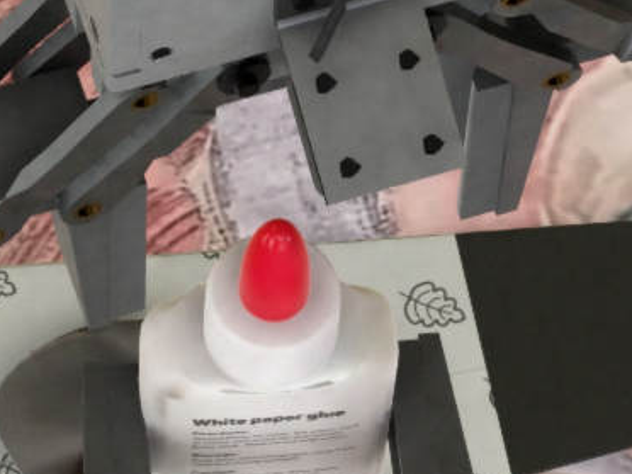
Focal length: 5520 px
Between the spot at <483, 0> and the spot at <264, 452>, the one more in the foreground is the spot at <483, 0>.
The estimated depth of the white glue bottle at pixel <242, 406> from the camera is 118.1 cm.
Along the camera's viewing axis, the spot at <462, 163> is 100.7 cm out.
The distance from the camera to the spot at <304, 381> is 117.2 cm.
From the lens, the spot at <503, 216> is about 144.7 cm away.
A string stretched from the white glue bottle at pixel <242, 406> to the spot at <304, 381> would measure 1.7 cm.
